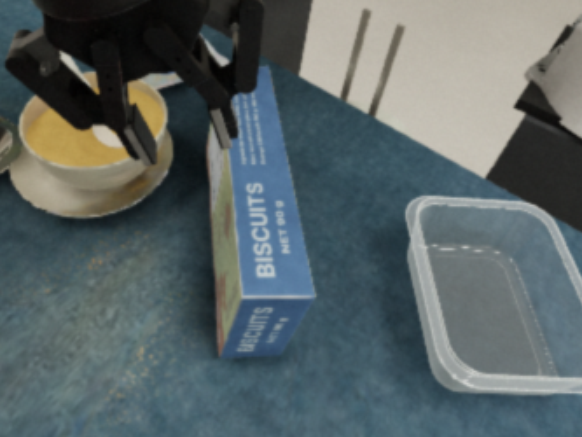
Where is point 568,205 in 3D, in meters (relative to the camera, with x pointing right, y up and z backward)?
(0.316, 0.020, -0.612)

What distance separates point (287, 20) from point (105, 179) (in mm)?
476

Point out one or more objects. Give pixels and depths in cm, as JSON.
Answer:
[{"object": "clear plastic container", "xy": [460, 259], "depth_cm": 44.3}, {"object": "off-white bowl", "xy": [107, 175], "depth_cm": 38.9}]

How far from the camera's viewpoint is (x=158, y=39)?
0.236 metres

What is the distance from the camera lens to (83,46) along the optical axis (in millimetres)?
241

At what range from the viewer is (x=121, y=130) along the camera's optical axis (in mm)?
290

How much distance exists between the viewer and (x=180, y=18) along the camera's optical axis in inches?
9.36

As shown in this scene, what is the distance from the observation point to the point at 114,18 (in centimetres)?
23.2

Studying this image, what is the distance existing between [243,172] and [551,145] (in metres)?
0.395

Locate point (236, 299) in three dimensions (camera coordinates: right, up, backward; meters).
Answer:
(-0.032, -0.045, -0.299)

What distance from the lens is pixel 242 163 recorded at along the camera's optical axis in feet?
1.137

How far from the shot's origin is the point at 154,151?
12.83 inches

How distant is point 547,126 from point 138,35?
48.0cm

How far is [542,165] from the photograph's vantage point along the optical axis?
0.596 metres
